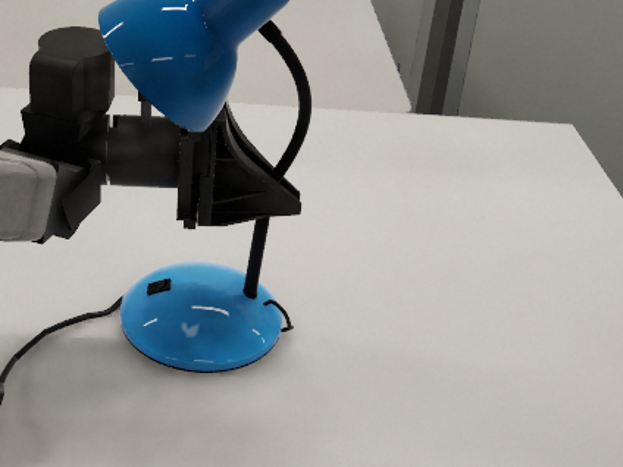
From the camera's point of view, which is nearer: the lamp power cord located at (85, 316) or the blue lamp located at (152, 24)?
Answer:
the blue lamp
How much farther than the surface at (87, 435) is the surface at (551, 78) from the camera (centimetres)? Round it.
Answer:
109 cm
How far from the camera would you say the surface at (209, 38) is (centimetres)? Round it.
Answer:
72 cm
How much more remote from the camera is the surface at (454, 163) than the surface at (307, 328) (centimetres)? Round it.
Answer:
31 cm
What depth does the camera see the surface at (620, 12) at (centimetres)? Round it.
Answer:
176 cm
